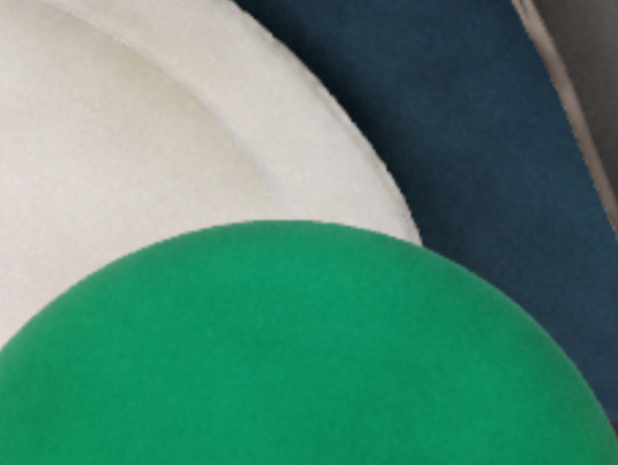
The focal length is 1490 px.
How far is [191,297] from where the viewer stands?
0.114 meters

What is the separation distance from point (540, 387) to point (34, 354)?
0.040 m

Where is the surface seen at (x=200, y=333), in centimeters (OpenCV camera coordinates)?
(-0.8, 0.7, 11.1)

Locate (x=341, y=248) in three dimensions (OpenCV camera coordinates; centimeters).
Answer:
(0.3, 0.1, 12.1)

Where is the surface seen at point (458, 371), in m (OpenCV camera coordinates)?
(0.011, 0.010, 0.111)

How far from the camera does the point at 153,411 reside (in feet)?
0.351

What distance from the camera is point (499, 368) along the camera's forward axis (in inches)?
4.49

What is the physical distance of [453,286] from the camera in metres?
0.120

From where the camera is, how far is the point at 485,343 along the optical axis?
0.115m

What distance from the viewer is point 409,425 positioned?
4.19 inches

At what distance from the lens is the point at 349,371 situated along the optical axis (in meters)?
0.108

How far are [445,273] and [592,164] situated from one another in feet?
0.213

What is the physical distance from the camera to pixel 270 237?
0.400 feet

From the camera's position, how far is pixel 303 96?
264 millimetres
